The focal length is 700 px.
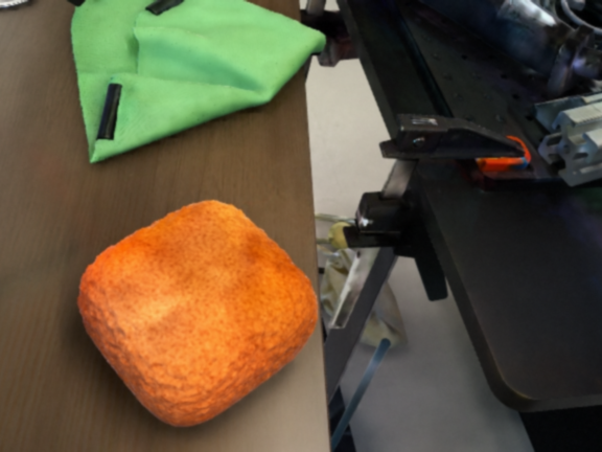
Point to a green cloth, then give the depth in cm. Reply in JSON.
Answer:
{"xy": [159, 83], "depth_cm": 50.2}

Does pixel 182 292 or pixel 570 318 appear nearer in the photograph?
pixel 182 292

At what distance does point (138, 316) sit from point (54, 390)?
7.1 centimetres

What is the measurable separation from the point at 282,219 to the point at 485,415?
87.4 cm

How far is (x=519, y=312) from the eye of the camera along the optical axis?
439 millimetres

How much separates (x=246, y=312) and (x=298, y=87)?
26.6cm

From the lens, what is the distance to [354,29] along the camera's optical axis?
61.8cm

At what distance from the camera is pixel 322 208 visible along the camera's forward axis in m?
1.440

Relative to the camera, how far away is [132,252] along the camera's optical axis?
346 millimetres

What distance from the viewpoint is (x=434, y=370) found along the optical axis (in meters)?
1.242

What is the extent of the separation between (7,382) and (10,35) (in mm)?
300

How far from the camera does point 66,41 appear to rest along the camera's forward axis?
541mm

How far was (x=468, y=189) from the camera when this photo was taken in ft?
1.651

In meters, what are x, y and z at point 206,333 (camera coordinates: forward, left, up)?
(0.327, 0.044, -0.050)

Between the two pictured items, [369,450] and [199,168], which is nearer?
[199,168]

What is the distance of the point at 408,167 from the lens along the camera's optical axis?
0.501 m

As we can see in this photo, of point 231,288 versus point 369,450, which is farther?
point 369,450

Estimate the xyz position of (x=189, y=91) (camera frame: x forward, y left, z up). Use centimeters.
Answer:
(49.8, 8.0, 9.6)
